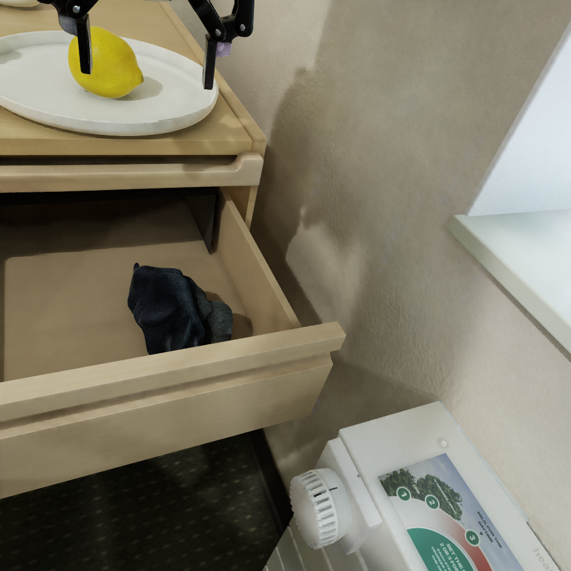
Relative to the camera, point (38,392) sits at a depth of 31.5cm.
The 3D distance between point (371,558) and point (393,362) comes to 20.7cm.
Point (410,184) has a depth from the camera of 47.1cm.
